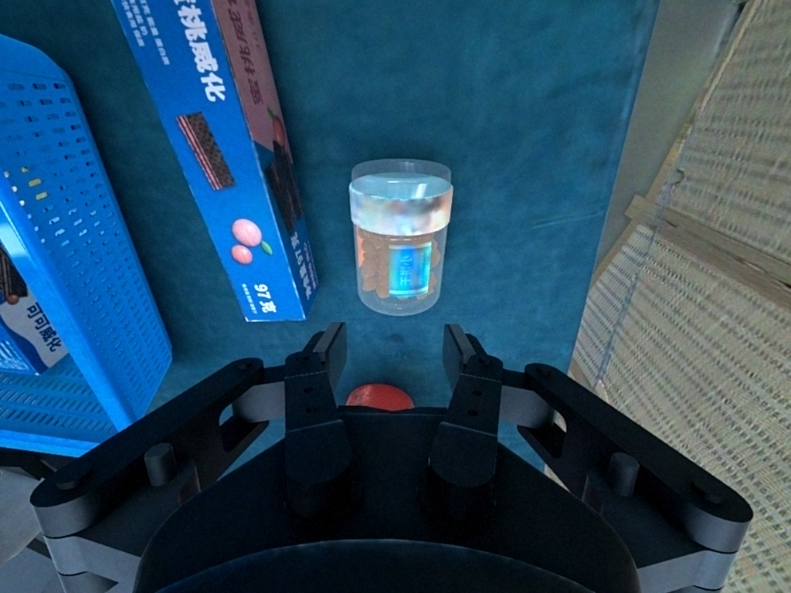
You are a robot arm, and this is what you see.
the blue basket at x=117, y=361 L-R distance from jaws ... 23.2 cm left.
the blue cookie box at x=230, y=154 side relative to gripper (left/right) ... Left.
the blue basket at x=117, y=361 camera range ... 25.5 cm.
the blue basket at x=117, y=361 vertical alignment error from the gripper's centerline, hand camera ... 5.7 cm down.
the clear jar at x=397, y=277 fingertip range ... 6.1 cm.
Image-frame vertical shift to point the fingers at the spot at x=202, y=133 ... Up.
